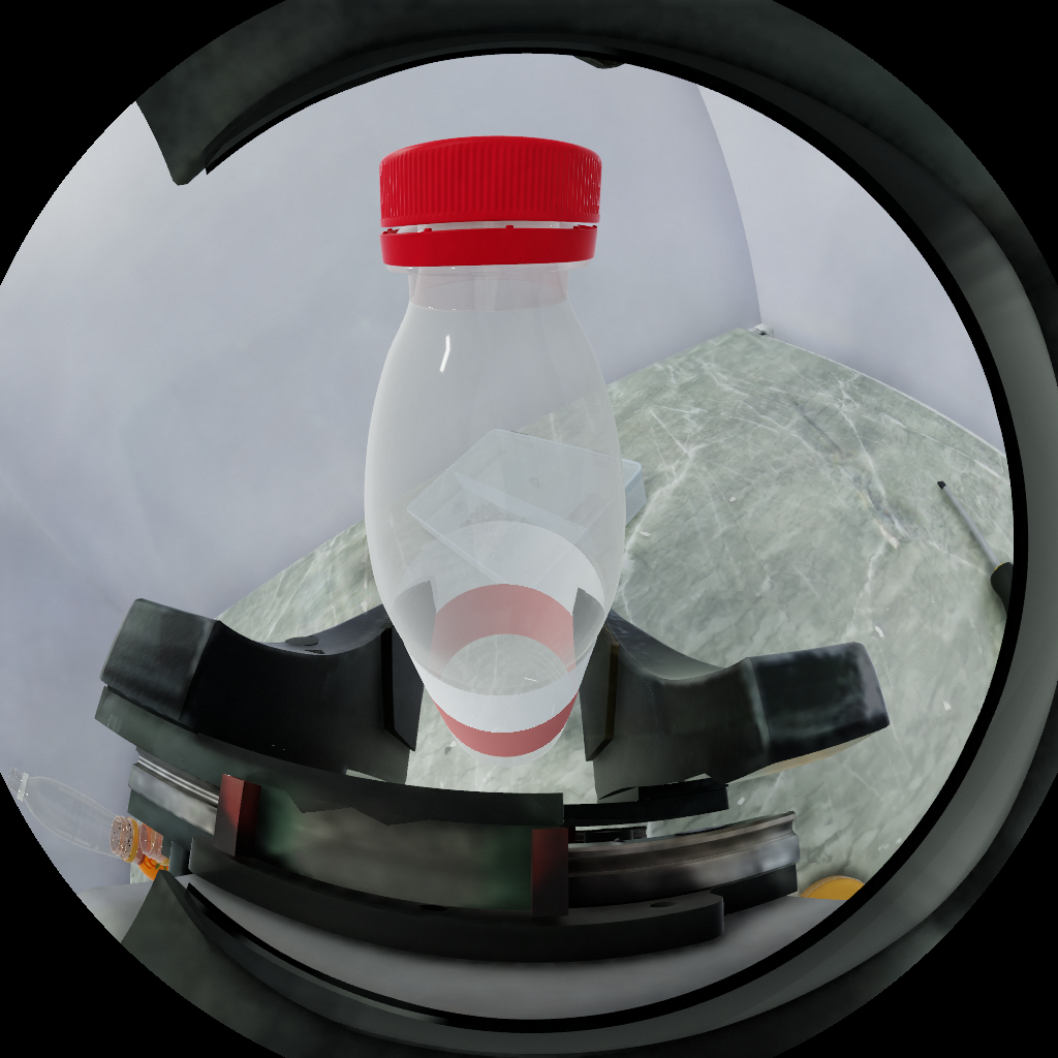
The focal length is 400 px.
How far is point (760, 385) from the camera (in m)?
0.38
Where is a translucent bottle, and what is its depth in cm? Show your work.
Position in the image: (499, 640)
Opposite edges: (364, 493), (625, 493)
Size in pixels = 625 - 364 = 261 px
Actual size ≈ 4.8 cm
Depth = focal length * actual size / size in pixels = 400 * 4.8 / 261 = 7.4 cm
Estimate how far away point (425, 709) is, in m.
0.27
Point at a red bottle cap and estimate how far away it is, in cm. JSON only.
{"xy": [471, 189], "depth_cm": 3.4}
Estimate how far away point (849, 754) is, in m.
0.14
